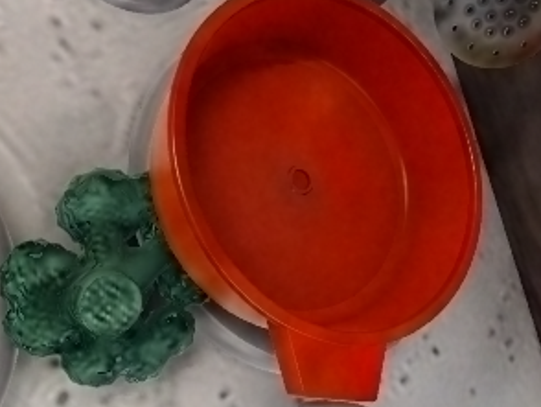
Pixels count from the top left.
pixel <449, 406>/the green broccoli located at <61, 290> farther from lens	Pixel <449, 406>
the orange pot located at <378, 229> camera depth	17.0 cm
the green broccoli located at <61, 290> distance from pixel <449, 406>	16.3 cm
